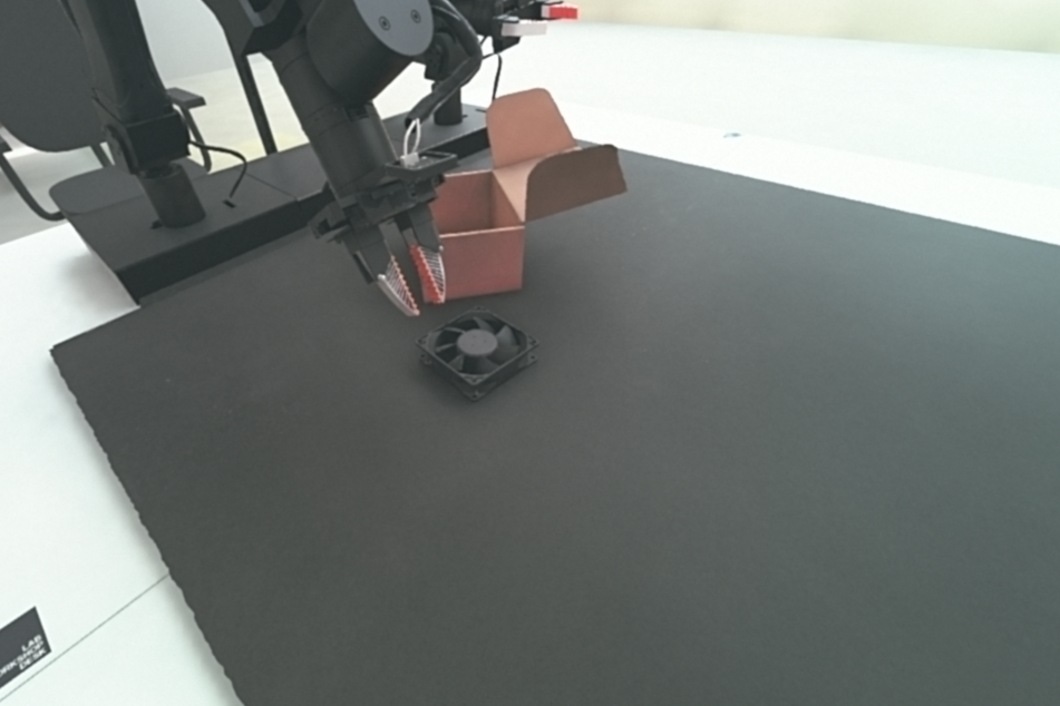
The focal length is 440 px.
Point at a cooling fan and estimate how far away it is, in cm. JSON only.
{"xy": [479, 355], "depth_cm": 44.0}
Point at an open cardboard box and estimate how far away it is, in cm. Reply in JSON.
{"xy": [534, 158], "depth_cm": 61.1}
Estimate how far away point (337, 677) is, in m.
0.275
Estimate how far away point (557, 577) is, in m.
0.312
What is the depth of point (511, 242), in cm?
50.9
